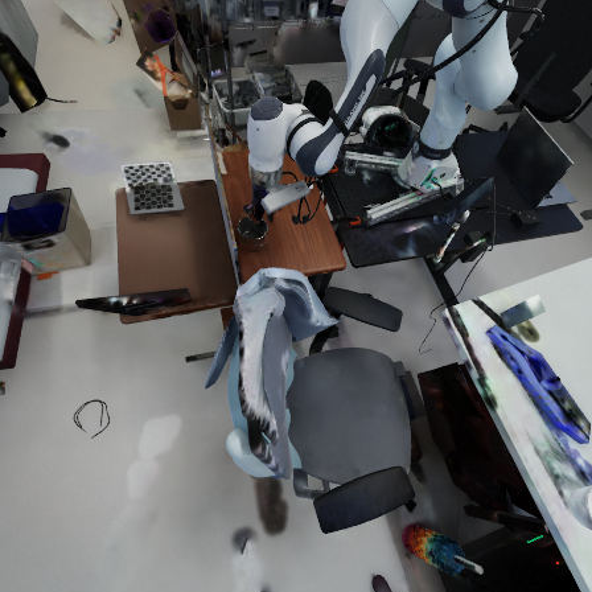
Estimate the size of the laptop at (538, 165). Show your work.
Real span ≈ 38.6 cm
Opposite edges: (511, 129), (567, 204)
Span in pixels = √((567 − 511)² + (204 − 129)²) = 94 px
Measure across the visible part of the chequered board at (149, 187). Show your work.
Real span ≈ 19.4 cm
Opposite edges: (125, 191), (176, 183)
Span in pixels = √((176 − 125)² + (191 − 183)²) = 52 px
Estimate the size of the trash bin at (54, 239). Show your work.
Real span ≈ 41.8 cm
Opposite edges: (33, 192), (45, 270)
Span in pixels = √((45 − 33)² + (270 − 192)²) = 79 px
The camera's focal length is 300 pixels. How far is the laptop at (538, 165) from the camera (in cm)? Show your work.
Distance from the camera = focal length × real span ÷ span in pixels = 300 × 38.6 ÷ 94 = 123.2 cm
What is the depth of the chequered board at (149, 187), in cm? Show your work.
Distance from the camera = focal length × real span ÷ span in pixels = 300 × 19.4 ÷ 52 = 111.9 cm
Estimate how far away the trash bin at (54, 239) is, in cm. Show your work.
Distance from the camera = focal length × real span ÷ span in pixels = 300 × 41.8 ÷ 79 = 158.7 cm
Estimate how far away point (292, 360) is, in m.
1.097
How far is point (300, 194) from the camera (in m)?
0.800
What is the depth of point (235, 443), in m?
0.582
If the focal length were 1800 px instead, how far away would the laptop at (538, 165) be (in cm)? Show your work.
Distance from the camera = focal length × real span ÷ span in pixels = 1800 × 38.6 ÷ 94 = 739.1 cm
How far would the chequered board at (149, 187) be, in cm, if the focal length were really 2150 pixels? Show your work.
Distance from the camera = focal length × real span ÷ span in pixels = 2150 × 19.4 ÷ 52 = 802.1 cm
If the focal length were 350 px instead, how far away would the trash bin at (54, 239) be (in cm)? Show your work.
Distance from the camera = focal length × real span ÷ span in pixels = 350 × 41.8 ÷ 79 = 185.2 cm
